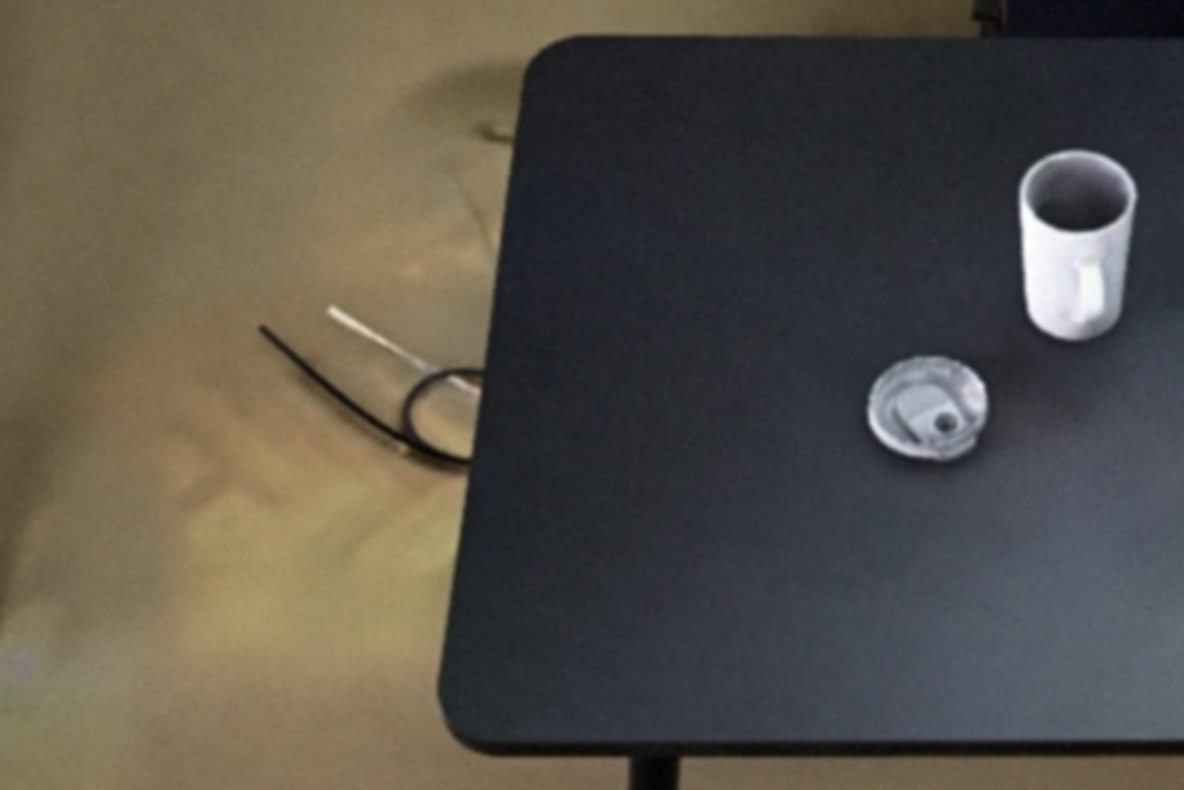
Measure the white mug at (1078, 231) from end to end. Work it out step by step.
Physical span ~ 14.6 cm
Edges: (1078, 150), (1078, 339)
Span in pixels = 339 - 150 = 189 px
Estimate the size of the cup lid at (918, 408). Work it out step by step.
Physical span ~ 8.5 cm
Edges: (869, 408), (984, 408)
Span in pixels = 984 - 869 = 115 px
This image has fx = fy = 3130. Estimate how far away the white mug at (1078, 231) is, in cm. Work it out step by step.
Distance from the camera = focal length * physical span / span in pixels = 3130 * 14.6 / 189 = 241.8 cm
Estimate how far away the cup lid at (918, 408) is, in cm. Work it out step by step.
Distance from the camera = focal length * physical span / span in pixels = 3130 * 8.5 / 115 = 231.3 cm
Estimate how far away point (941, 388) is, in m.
2.332
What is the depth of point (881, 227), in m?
2.449
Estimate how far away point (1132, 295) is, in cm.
240.6
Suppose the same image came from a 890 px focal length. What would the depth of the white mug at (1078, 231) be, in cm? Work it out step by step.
Distance from the camera = focal length * physical span / span in pixels = 890 * 14.6 / 189 = 68.8 cm
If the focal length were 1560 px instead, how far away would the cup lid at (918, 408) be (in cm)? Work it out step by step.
Distance from the camera = focal length * physical span / span in pixels = 1560 * 8.5 / 115 = 115.3 cm
